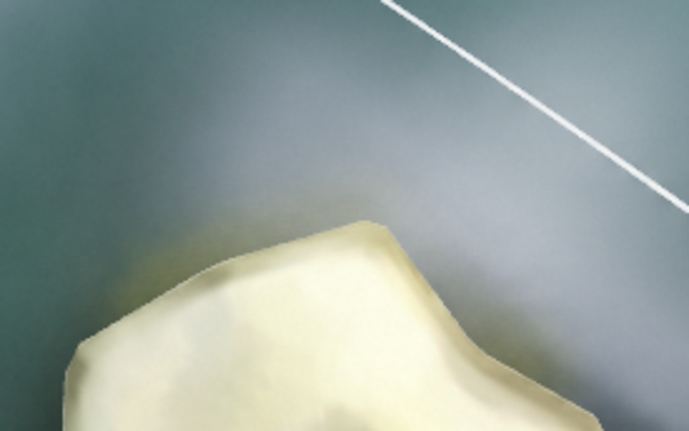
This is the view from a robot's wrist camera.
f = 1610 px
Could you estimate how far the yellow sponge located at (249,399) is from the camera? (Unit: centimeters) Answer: 15.6 centimeters.
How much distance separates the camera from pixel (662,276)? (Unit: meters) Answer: 0.178 meters.
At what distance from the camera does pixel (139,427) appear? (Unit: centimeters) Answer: 15.6 centimeters.
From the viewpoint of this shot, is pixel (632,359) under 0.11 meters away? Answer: No.
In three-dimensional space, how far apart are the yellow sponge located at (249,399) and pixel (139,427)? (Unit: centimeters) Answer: 1.1 centimeters.
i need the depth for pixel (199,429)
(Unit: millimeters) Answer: 157 millimeters.
